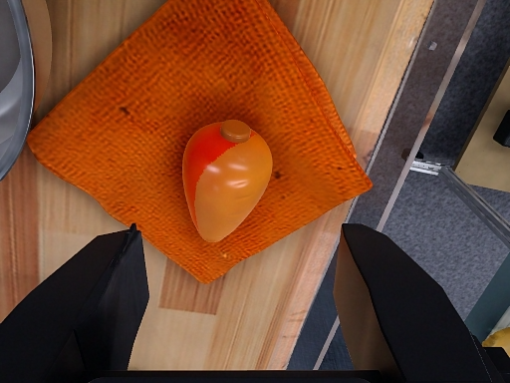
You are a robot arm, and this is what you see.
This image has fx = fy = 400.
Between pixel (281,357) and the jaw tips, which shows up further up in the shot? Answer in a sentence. The jaw tips are further up in the shot.
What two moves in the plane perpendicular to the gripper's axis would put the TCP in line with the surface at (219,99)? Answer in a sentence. It's 0.9 cm left and 2.9 cm up in the gripper's frame.
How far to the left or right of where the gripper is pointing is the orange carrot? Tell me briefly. Just about 0.4 cm left.
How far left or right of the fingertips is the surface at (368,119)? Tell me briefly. Approximately 5.1 cm right.
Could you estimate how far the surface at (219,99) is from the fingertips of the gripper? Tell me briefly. 6.9 cm, roughly.
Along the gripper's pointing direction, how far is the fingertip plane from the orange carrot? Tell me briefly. 3.6 cm from the fingertips.
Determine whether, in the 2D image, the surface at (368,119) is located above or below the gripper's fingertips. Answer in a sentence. In the 2D image, the surface at (368,119) is above the gripper's fingertips.
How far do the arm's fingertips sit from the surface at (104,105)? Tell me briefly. Close to 8.5 cm.
